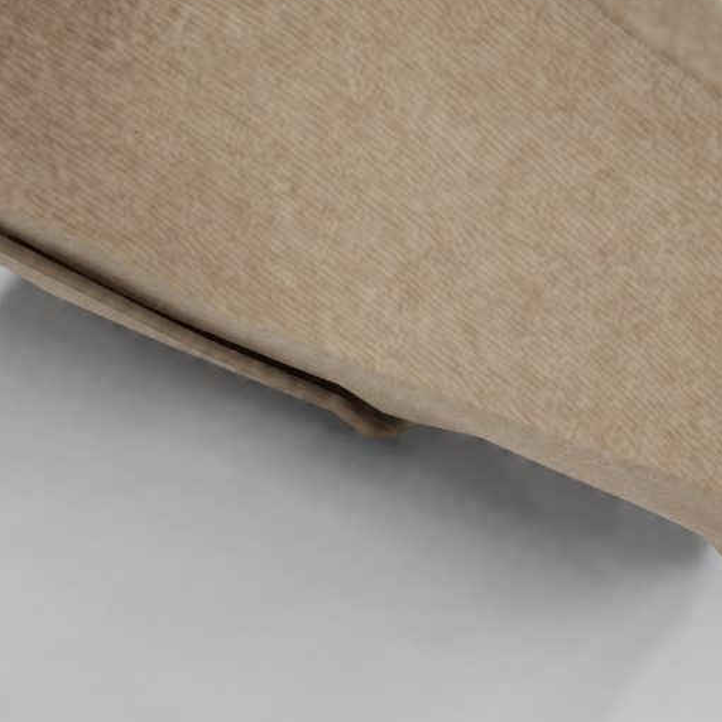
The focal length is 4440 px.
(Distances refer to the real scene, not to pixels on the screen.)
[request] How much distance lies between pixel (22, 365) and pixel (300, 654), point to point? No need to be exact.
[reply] 10 cm.
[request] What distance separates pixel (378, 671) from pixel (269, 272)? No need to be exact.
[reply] 14 cm.
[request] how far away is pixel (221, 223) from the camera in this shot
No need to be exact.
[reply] 83 cm.
